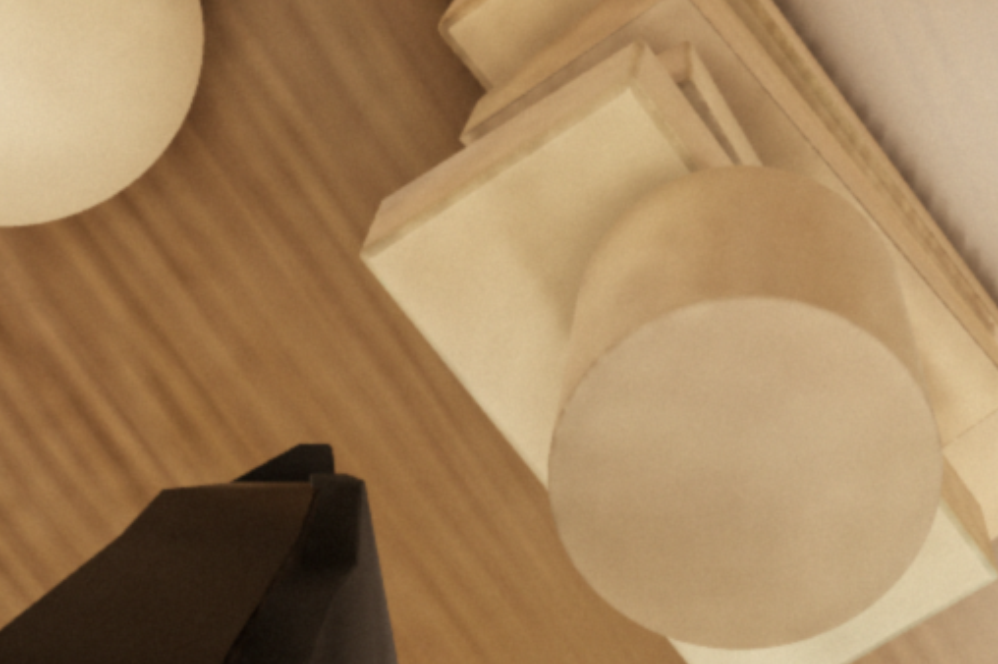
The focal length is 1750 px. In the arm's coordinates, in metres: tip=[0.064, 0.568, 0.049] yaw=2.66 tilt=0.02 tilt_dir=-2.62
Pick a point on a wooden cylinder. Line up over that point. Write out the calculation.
Wooden cylinder: pixel (804, 505)
Spot straight below the gripper: (769, 470)
Offset right in the image ≈ 0.003 m
Offset up in the image ≈ -0.003 m
Image right, in the arm's axes = (cos(yaw), sin(yaw)) = (cos(2.66), sin(2.66)) = (-0.886, 0.463)
Image up, in the arm's axes = (-sin(yaw), cos(yaw)) = (-0.463, -0.886)
Move = offset right × image right + offset up × image up = 0.003 × (-0.886, 0.463) + (-0.003) × (-0.463, -0.886) = (-0.001, 0.004) m
Goal = tip + move = (0.064, 0.568) + (-0.001, 0.004) = (0.063, 0.572) m
Distance to move = √((-0.001)² + 0.004²) = 0.004 m
Lined up before the move (within 0.02 m)? 0.004 < 0.02, so yes
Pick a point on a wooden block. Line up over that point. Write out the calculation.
Wooden block: pixel (494, 213)
Spot straight below the gripper: (769, 470)
Offset right in the image ≈ -0.023 m
Offset up in the image ≈ 0.009 m
Image right, in the arm's axes = (cos(yaw), sin(yaw)) = (cos(2.66), sin(2.66)) = (-0.886, 0.463)
Image up, in the arm's axes = (-sin(yaw), cos(yaw)) = (-0.463, -0.886)
Move = offset right × image right + offset up × image up = -0.023 × (-0.886, 0.463) + 0.009 × (-0.463, -0.886) = (0.016, -0.019) m
Goal = tip + move = (0.064, 0.568) + (0.016, -0.019) = (0.080, 0.549) m
Distance to move = √(0.016² + (-0.019)²) = 0.025 m
Lined up before the move (within 0.02 m)? 0.025 ≥ 0.02, so no
